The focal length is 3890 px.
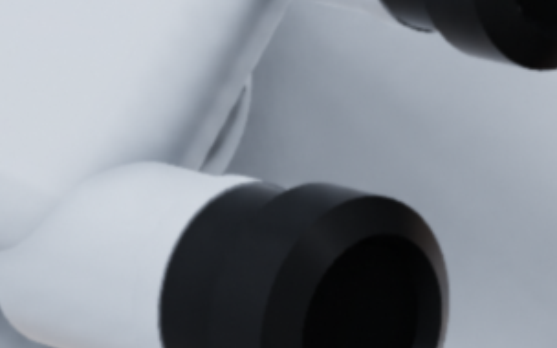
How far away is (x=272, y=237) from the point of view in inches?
19.86

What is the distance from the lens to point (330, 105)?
608 mm

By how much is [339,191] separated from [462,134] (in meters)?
0.106

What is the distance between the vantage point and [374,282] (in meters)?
0.512

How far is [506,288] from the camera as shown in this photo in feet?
2.017

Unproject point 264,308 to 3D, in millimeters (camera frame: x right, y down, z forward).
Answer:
(-2, 17, 500)

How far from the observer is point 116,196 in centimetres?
53.1

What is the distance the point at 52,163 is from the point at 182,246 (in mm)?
30

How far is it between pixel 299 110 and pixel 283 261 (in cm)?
10.8

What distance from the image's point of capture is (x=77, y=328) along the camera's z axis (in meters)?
0.534

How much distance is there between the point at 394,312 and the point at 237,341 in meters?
0.024

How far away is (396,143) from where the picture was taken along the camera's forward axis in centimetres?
61.1

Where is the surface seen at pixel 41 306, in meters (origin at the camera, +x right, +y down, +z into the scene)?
(-0.033, 0.018, 0.538)

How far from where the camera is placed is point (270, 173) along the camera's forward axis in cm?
60.4

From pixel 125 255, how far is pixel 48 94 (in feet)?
0.098

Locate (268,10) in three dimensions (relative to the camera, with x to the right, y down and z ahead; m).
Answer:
(-0.001, -0.023, 0.556)

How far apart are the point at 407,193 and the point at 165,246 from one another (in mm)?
100

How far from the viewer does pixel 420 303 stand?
51.9 cm
